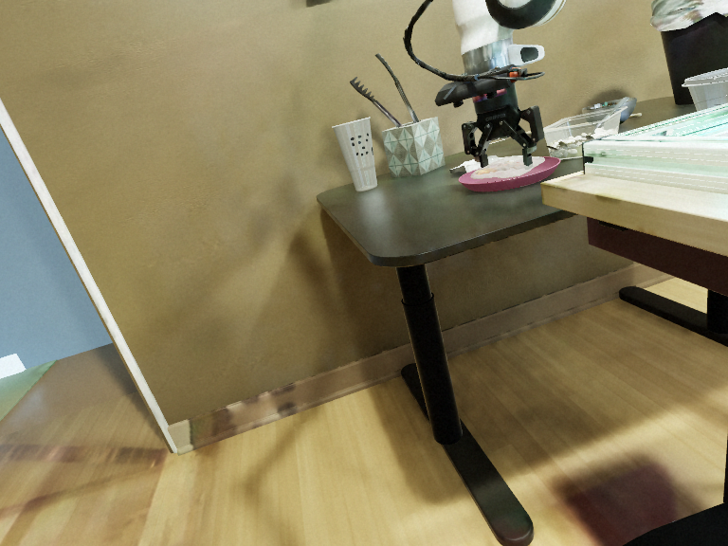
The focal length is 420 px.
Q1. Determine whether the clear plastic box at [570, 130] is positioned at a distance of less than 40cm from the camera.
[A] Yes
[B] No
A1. [B]

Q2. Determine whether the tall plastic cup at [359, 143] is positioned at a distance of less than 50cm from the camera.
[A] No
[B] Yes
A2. [A]

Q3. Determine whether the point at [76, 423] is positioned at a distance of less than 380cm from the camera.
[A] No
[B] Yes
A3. [B]

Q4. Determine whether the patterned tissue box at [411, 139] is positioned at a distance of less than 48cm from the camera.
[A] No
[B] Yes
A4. [A]

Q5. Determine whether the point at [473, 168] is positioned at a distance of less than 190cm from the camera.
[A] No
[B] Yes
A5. [B]

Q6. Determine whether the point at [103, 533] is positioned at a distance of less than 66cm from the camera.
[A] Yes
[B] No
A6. [B]

